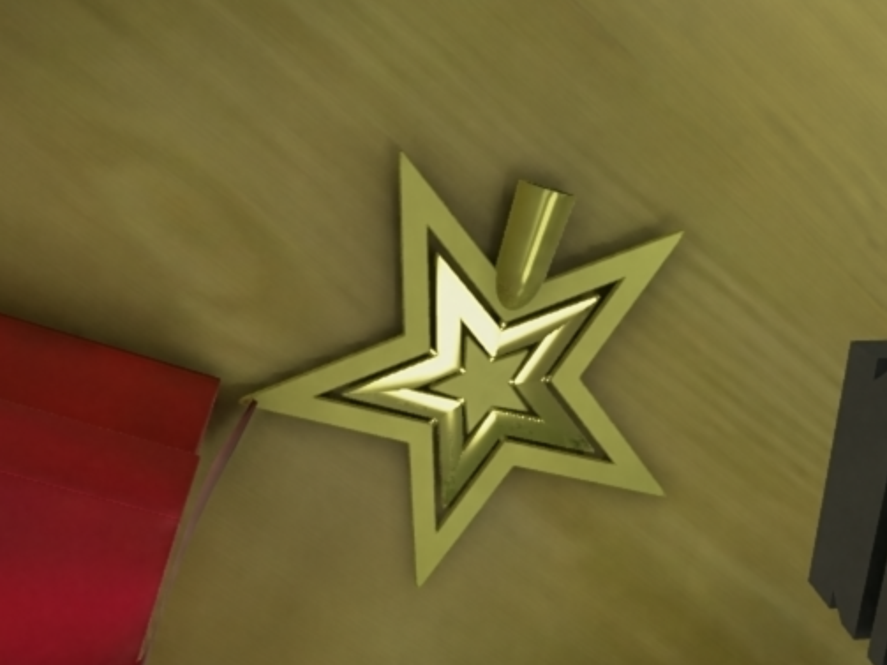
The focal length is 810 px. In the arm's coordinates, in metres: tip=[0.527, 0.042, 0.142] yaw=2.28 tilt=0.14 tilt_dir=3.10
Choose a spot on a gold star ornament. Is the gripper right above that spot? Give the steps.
Gold star ornament: pixel (512, 281)
Going straight down, the gripper lands at: (333, 234)
Offset right in the picture ≈ 0.054 m
Offset up in the picture ≈ -0.015 m
Picture right, in the arm's axes = (cos(yaw), sin(yaw)) = (cos(2.28), sin(2.28)) = (-0.651, 0.759)
Picture up, in the arm's axes = (-sin(yaw), cos(yaw)) = (-0.759, -0.651)
Move = offset right · picture right + offset up · picture up = 0.054 · (-0.651, 0.759) + (-0.015) · (-0.759, -0.651) = (-0.024, 0.051) m
Goal = tip + move = (0.527, 0.042) + (-0.024, 0.051) = (0.503, 0.093) m
Distance to move = √((-0.024)² + 0.051²) = 0.056 m
Lined up (within 0.02 m)? 0.056 ≥ 0.02, so no
